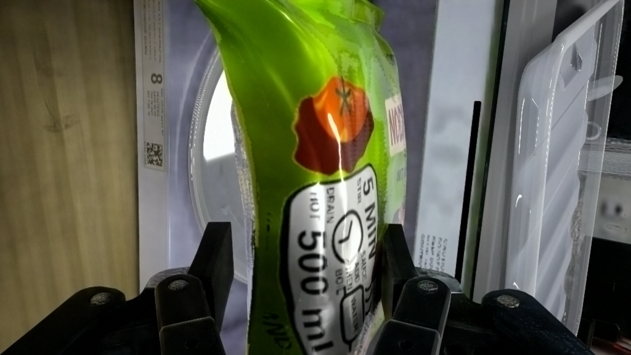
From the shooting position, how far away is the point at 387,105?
174 millimetres

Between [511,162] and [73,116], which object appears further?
[73,116]

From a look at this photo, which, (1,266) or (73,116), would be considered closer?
(1,266)

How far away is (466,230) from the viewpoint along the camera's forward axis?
0.24 m

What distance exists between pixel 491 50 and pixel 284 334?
14.8 centimetres

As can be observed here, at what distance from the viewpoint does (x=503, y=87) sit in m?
0.22

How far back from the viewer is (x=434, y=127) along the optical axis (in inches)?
9.40

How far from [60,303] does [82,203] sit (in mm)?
67

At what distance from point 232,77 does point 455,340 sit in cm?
8.3

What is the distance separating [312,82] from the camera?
122mm

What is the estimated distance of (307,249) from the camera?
13.5cm

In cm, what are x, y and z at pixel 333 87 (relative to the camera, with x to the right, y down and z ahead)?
(0.4, -2.2, 12.9)

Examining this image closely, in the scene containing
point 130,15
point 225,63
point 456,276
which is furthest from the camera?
point 130,15

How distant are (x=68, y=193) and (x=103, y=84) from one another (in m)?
0.07

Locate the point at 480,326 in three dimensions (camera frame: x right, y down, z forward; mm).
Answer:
(40, 36, 130)

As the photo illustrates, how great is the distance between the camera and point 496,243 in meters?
0.26

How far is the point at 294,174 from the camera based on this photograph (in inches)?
5.11
